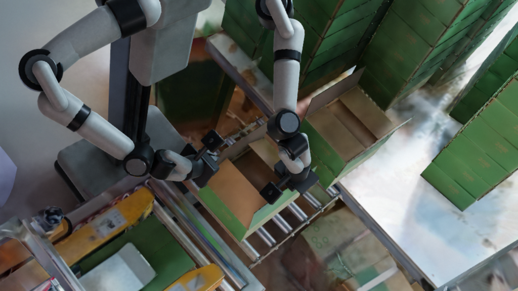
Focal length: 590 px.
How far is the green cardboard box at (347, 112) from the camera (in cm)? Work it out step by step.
Physical size ≈ 21.9 cm
Endpoints: (328, 87), (373, 146)
Apparent size = √((373 − 328)² + (146 − 87)²) = 74 px
Distance from the camera = focal length × physical size ÷ apparent size = 590 × 21.9 ÷ 74 = 174.6 cm
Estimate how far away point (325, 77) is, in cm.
199.7
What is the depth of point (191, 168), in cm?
140.2
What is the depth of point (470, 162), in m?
1.785
